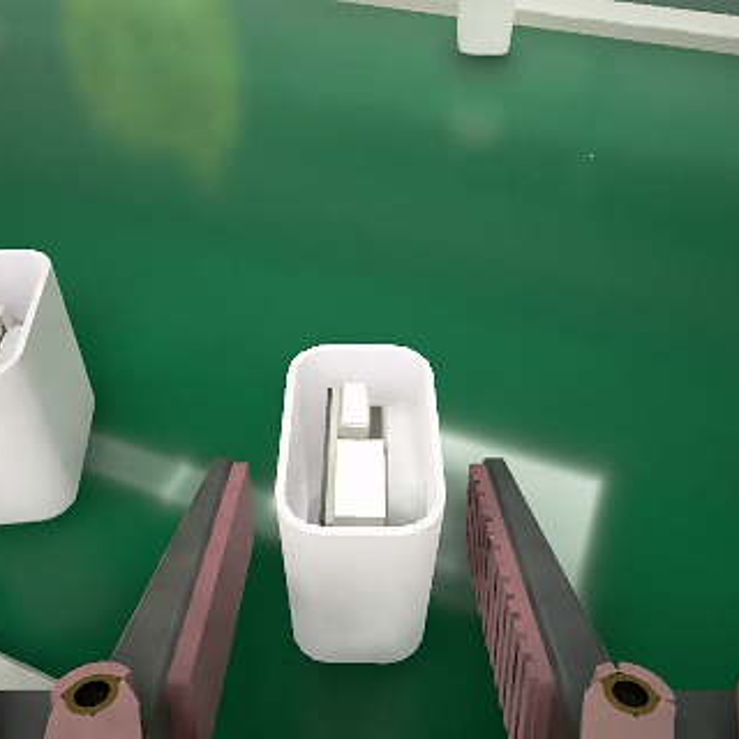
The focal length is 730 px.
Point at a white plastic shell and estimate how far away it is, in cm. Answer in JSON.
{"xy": [354, 592], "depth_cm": 12.3}
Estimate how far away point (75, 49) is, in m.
0.385
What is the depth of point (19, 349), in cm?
14.2
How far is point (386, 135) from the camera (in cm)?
31.3
